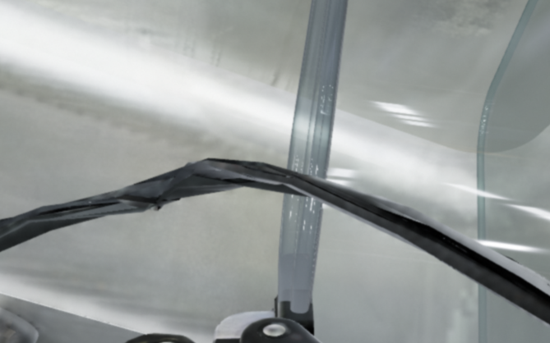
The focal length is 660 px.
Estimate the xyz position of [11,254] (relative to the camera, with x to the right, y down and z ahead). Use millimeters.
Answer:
(-105, 33, 266)

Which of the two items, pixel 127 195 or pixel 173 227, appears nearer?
pixel 127 195

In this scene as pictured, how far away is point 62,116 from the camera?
1.017 ft

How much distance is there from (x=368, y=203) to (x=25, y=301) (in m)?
0.222

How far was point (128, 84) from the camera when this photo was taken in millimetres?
319

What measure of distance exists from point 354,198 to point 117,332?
0.716 ft

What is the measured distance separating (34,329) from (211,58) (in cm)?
14.3

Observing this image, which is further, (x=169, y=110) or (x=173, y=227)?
(x=169, y=110)

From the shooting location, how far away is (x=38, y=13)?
306mm

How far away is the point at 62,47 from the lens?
0.314 meters

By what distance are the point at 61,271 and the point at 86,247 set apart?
0.014m

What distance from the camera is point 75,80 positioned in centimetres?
31.7

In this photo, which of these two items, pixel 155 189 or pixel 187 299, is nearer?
pixel 155 189

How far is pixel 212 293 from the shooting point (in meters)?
0.280

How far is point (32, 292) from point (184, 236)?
0.216 feet

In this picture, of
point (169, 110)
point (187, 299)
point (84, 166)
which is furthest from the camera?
point (169, 110)

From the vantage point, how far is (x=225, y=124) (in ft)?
1.065

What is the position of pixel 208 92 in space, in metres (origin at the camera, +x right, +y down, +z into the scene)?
(-0.032, -0.038, 0.320)

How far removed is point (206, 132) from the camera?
0.323 m

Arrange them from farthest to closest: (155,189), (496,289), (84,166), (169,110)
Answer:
(169,110), (84,166), (155,189), (496,289)

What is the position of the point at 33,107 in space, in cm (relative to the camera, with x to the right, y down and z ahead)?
(-11.1, -3.0, 30.9)

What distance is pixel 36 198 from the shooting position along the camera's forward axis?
0.283 meters

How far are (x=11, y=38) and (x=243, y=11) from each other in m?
0.114
